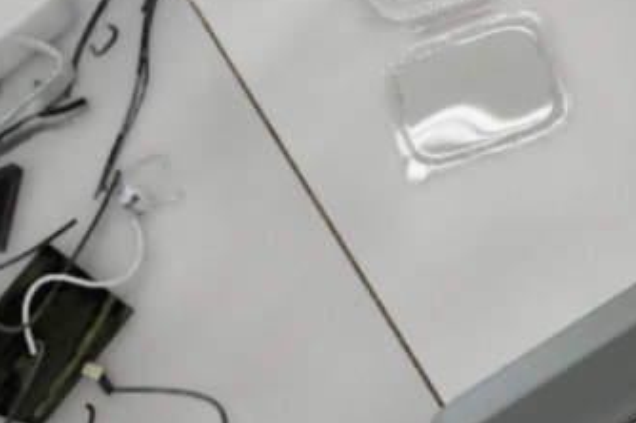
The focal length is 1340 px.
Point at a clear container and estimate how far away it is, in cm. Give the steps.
Position in the image: (435, 115)
Endpoints: (390, 123), (559, 62)
Span in pixels = sqrt((559 - 390)**2 + (123 - 62)**2) = 180 px
Real span ~ 18.6 cm
Distance = focal length * real span / span in pixels = 1340 * 18.6 / 180 = 138.5 cm
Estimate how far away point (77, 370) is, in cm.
143.0
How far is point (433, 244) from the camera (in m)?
1.382
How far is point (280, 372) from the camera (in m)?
1.384
